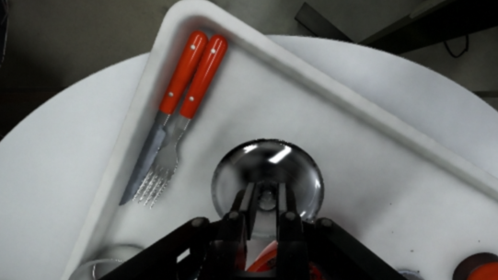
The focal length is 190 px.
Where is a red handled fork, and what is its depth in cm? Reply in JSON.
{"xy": [190, 104], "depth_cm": 18.9}
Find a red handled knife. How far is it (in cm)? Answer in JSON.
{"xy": [153, 144], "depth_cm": 20.3}
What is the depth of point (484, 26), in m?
0.34
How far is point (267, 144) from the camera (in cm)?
14.8
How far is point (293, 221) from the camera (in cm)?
10.3
